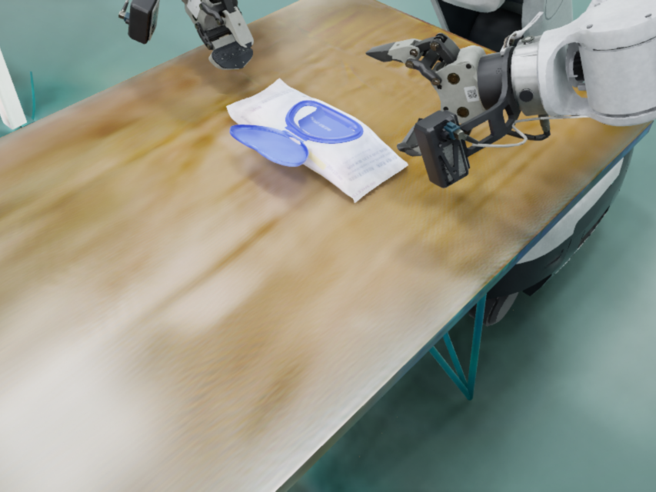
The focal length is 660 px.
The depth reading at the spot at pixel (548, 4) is 44.7 inches.
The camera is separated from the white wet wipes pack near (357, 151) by 32.1 inches.
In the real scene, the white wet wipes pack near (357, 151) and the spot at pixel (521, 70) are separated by 9.8 inches, point to point.
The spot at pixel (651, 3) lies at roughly 22.3 inches from the camera.
